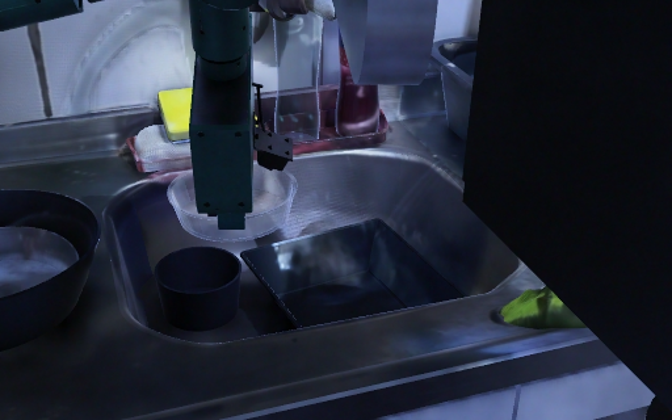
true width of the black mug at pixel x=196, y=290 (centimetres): 9.1
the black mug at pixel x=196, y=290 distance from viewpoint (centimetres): 101.5
